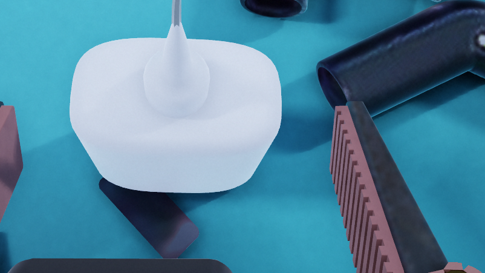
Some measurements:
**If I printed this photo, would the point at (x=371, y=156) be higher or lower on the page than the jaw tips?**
lower

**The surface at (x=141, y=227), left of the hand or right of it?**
left

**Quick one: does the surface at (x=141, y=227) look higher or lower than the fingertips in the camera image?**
lower

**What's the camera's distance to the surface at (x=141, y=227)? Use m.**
0.209

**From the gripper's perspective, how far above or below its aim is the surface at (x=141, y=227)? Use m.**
down: 0.047

